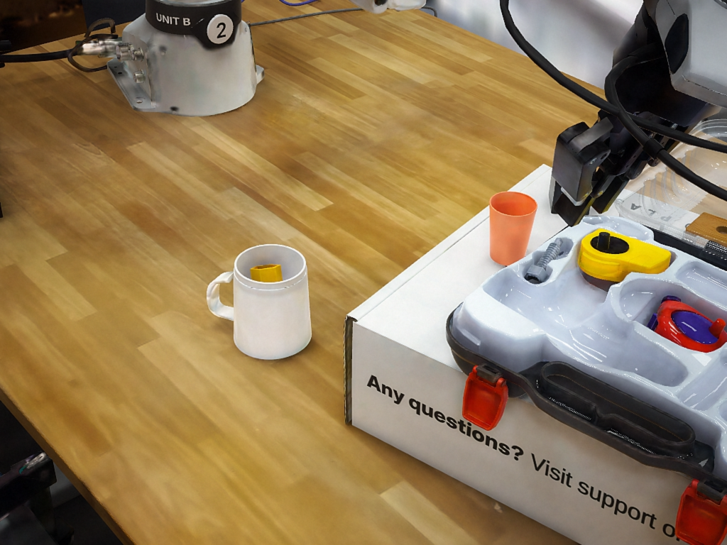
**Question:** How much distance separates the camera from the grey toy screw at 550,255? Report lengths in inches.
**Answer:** 32.5

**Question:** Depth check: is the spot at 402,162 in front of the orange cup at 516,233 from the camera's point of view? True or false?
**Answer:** False.

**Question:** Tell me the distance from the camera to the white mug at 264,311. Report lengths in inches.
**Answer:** 37.4

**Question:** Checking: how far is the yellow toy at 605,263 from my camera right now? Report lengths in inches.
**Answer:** 32.3

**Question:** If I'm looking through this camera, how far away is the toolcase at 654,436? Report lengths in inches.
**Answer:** 26.7

